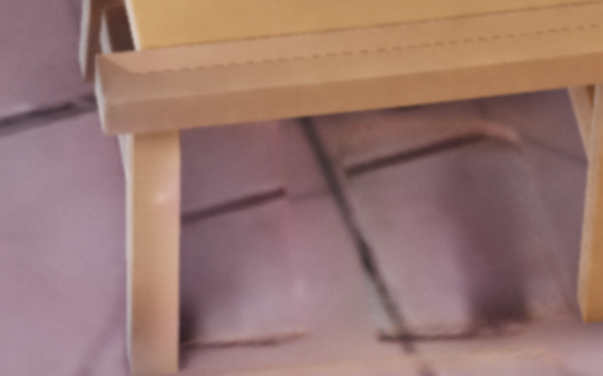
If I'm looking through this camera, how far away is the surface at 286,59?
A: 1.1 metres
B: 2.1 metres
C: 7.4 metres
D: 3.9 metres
B: 2.1 metres
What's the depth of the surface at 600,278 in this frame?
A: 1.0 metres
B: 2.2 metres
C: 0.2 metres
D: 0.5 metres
B: 2.2 metres
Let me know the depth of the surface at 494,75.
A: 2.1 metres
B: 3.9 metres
A: 2.1 metres
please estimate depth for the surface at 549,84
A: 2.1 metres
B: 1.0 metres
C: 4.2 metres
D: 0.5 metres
A: 2.1 metres
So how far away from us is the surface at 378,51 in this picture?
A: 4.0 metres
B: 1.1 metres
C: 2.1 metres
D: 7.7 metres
C: 2.1 metres
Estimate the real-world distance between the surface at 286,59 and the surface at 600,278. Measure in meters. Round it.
0.3 metres
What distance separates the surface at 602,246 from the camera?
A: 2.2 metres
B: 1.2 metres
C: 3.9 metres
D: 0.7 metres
A: 2.2 metres
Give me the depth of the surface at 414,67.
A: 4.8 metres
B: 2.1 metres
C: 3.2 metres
B: 2.1 metres
